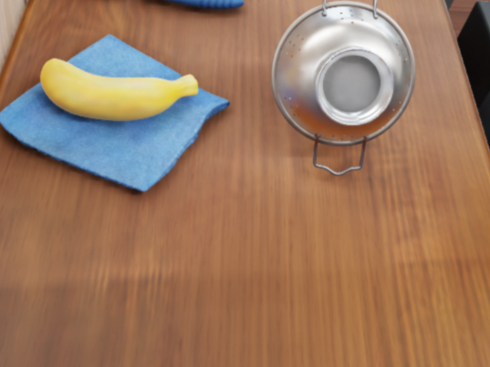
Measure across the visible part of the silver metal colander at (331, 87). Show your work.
Actual span ≈ 9.7 cm
Opposite edges: (298, 131), (387, 15)
Apparent span = √((387 - 298)² + (131 - 15)²) = 146 px
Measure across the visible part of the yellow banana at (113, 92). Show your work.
Actual span ≈ 8.6 cm
Opposite edges: (41, 84), (176, 100)
Apparent span = √((176 - 41)² + (100 - 84)²) = 136 px
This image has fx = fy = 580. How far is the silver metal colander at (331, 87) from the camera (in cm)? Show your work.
Depth = focal length · actual span / apparent span = 580 · 9.7 / 146 = 38.5 cm
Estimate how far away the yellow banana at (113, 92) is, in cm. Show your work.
Depth = focal length · actual span / apparent span = 580 · 8.6 / 136 = 36.7 cm
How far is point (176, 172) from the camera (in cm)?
39.2
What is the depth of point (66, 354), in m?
0.309
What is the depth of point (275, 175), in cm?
40.5
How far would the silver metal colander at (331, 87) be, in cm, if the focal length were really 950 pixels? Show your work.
Depth = focal length · actual span / apparent span = 950 · 9.7 / 146 = 63.1 cm
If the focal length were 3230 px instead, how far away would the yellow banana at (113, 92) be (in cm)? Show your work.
Depth = focal length · actual span / apparent span = 3230 · 8.6 / 136 = 204.2 cm
